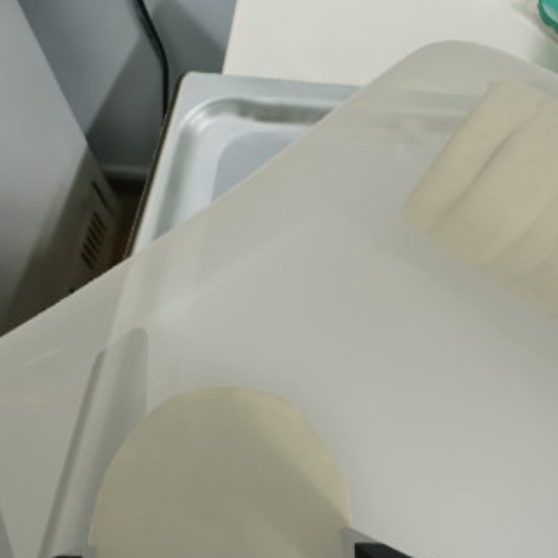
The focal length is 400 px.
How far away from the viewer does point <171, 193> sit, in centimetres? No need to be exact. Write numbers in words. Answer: Fourteen centimetres
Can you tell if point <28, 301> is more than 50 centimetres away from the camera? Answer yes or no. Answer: Yes
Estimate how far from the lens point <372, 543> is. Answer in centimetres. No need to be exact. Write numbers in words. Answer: Seven centimetres
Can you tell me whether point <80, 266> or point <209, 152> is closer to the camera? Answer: Point <209, 152>
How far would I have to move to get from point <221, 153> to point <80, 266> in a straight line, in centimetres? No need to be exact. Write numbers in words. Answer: Eighty-five centimetres
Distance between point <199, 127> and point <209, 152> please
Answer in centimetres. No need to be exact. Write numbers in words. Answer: One centimetre
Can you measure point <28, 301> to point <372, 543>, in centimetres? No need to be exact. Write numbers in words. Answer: Seventy-eight centimetres
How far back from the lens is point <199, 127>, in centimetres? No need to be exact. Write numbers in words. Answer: Sixteen centimetres
